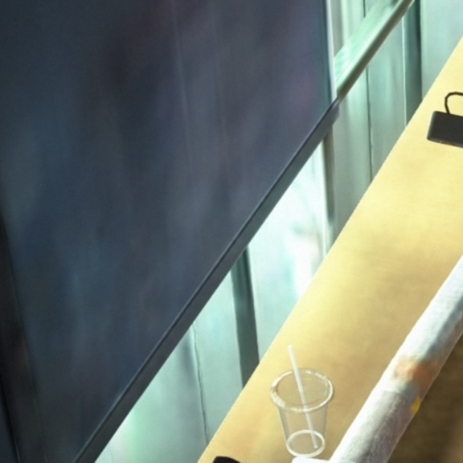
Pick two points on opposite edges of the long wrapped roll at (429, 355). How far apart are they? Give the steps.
Actual size ≈ 7.2 cm
Endpoints: (405, 340), (444, 364)
Size in the image = √((444 - 405)² + (364 - 340)²) = 46 px
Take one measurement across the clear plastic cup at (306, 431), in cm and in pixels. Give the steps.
Actual size ≈ 6.3 cm
Endpoints: (283, 433), (326, 430)
Size in the image = √((326 - 283)² + (433 - 430)²) = 43 px
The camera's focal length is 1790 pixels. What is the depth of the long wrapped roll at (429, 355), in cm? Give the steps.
Distance = focal length × actual size / size in the image = 1790 × 7.2 / 46 = 280.2 cm
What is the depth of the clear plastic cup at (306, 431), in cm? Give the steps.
Distance = focal length × actual size / size in the image = 1790 × 6.3 / 43 = 262.3 cm
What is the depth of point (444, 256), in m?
3.06
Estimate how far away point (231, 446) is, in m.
2.69
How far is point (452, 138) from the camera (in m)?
2.21
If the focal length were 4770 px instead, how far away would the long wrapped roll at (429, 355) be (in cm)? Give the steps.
Distance = focal length × actual size / size in the image = 4770 × 7.2 / 46 = 746.6 cm
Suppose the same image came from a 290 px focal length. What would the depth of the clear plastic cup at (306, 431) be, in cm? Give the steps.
Distance = focal length × actual size / size in the image = 290 × 6.3 / 43 = 42.5 cm
